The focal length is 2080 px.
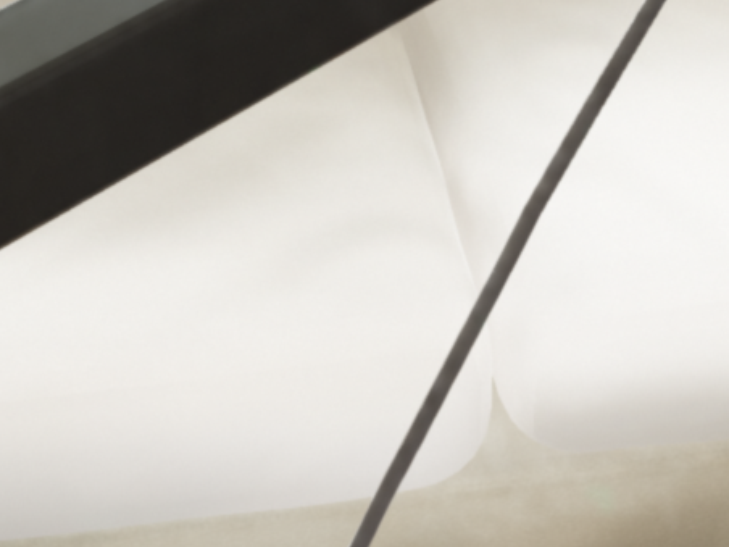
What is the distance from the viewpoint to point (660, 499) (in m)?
1.422

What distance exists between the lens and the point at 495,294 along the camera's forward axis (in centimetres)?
41.8

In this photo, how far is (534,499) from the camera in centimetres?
140.0

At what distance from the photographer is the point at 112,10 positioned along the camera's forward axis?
0.282 m

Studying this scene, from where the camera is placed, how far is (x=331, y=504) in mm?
1372

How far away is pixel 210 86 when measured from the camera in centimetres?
29.6

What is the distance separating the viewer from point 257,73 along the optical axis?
30.2 cm

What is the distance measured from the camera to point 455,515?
139.7 cm
